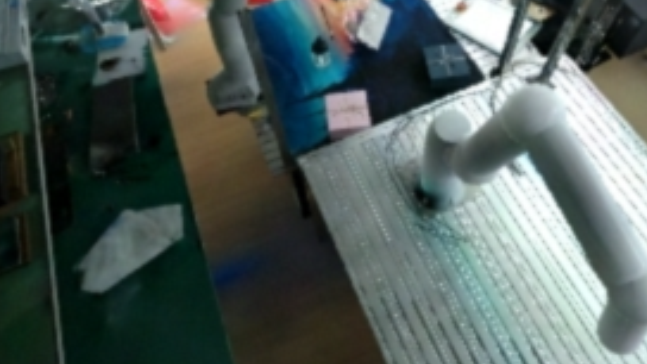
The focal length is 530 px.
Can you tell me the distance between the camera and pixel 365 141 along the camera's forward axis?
1.853m

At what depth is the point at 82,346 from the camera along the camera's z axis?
1.719m

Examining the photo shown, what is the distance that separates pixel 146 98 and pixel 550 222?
60.12 inches

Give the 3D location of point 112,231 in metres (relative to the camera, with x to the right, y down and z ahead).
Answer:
(-0.708, 0.147, 1.846)

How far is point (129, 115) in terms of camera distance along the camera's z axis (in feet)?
6.621

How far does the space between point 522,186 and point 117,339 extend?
134.4 cm

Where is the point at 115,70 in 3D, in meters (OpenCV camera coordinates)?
(-0.859, -0.475, 2.143)

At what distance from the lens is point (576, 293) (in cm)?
161.9

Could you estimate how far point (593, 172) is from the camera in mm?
979

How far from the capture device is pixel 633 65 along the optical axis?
202.6cm

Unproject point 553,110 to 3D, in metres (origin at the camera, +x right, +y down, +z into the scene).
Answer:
(0.431, -0.141, 0.986)

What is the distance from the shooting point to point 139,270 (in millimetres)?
1800

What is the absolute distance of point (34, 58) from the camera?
2204 millimetres

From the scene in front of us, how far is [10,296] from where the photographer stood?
1.471m
